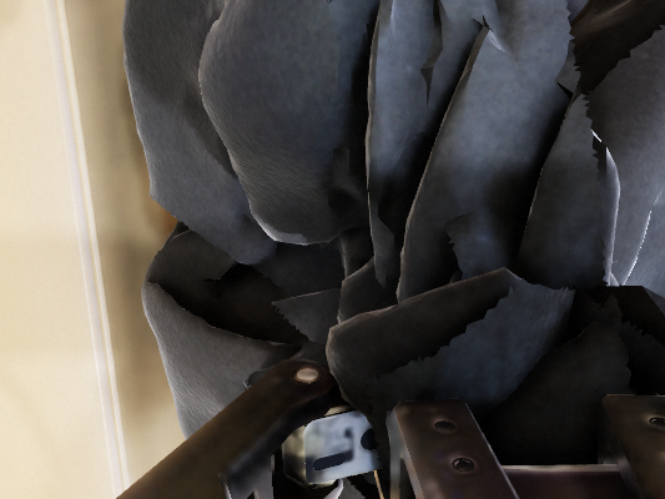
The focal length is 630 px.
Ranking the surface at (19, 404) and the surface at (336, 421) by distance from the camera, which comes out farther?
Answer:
the surface at (19, 404)
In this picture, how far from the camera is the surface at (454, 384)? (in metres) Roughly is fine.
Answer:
0.10 m
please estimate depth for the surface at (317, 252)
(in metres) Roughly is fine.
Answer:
0.19 m
